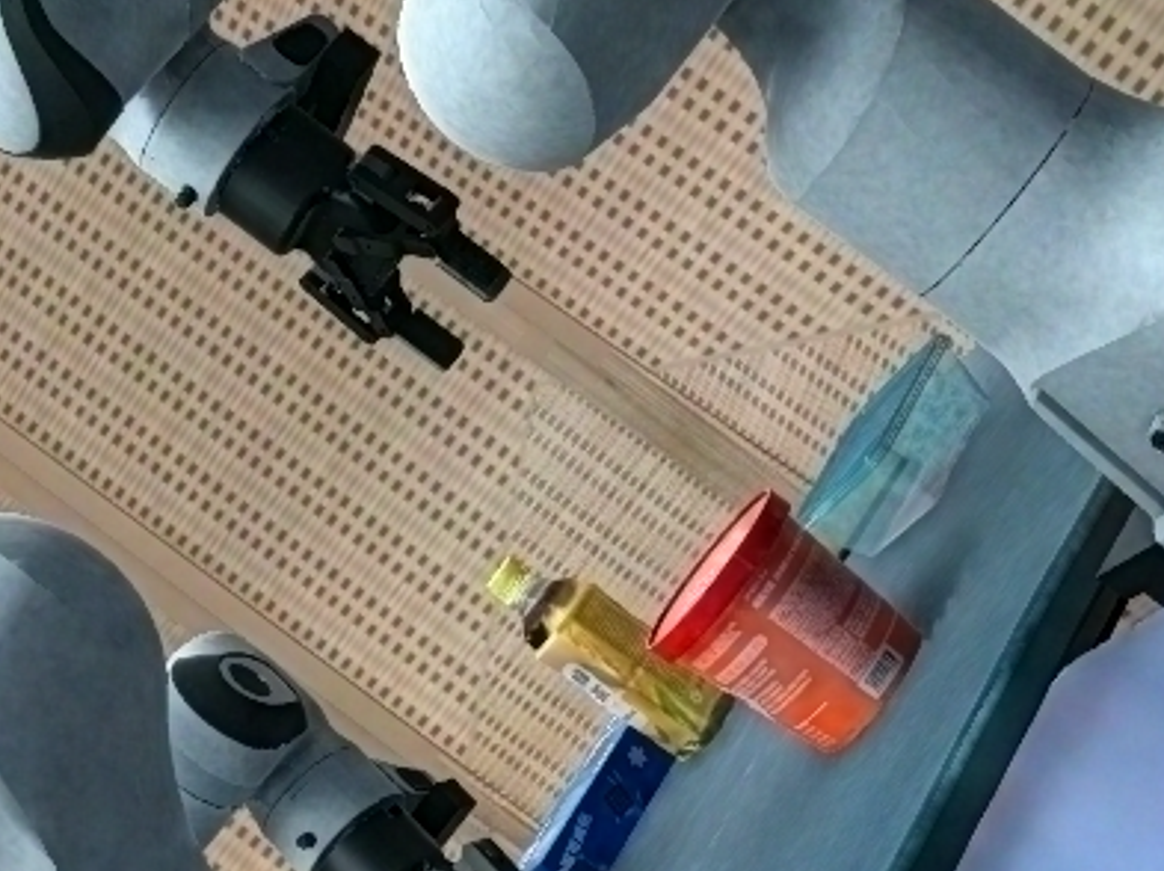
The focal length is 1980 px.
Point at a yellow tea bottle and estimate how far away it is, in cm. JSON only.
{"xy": [661, 700], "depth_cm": 145.2}
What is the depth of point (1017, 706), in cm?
93.9
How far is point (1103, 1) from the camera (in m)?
1.60
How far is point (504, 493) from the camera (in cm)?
203.4
